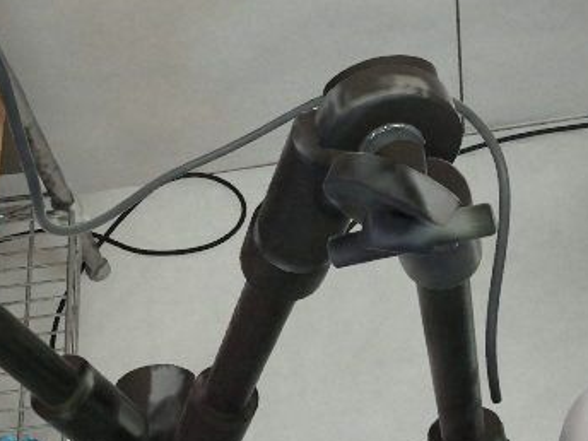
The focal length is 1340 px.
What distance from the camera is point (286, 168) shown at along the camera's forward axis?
1.105ft

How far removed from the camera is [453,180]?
0.33 metres

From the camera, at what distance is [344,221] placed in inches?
13.59

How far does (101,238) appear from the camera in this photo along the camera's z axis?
1.53 m

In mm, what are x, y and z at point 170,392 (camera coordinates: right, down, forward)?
(-45, 63, 487)

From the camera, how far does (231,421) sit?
44.9cm

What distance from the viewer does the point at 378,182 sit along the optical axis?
31.1 cm

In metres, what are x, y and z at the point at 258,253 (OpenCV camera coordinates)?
(-0.009, 0.009, 0.359)

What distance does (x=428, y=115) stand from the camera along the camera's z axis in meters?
0.33

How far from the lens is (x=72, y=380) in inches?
17.44

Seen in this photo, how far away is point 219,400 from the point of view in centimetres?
44.3
